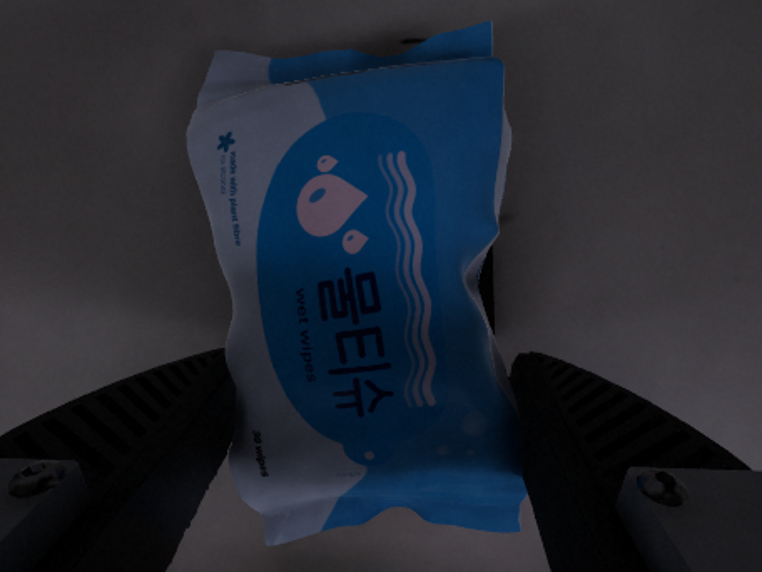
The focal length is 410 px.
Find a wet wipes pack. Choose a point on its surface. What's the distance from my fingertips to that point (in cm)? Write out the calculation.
Where the fingertips would meet: pixel (378, 380), depth ≈ 12.9 cm
Wet wipes pack: pixel (385, 373), depth ≈ 9.0 cm
Forward = object depth - fingertip depth = 9.0 - 12.9 = -3.9 cm
Right of the fingertips ≈ 0.4 cm
Down from the fingertips ≈ -0.6 cm
Distance = sqrt(forward^2 + right^2 + down^2) = sqrt((-3.9)^2 + 0.4^2 + (-0.6)^2) = 4.0 cm
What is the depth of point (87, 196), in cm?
15.9
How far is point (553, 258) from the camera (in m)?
0.158
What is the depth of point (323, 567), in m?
0.181
